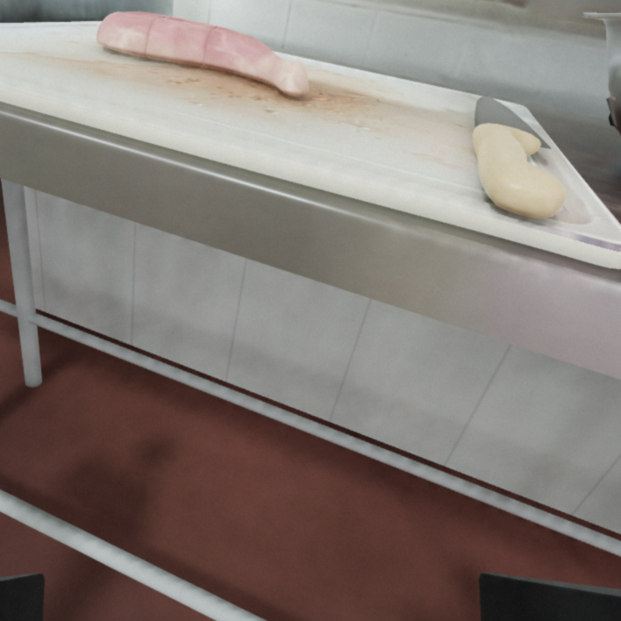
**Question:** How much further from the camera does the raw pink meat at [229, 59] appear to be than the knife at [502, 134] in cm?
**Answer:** About 10.5 cm.

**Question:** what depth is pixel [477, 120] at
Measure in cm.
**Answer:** About 36.1 cm.

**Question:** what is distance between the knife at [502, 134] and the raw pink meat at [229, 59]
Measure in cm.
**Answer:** About 23.3 cm.

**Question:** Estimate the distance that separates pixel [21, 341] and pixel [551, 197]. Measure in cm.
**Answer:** About 118.4 cm.

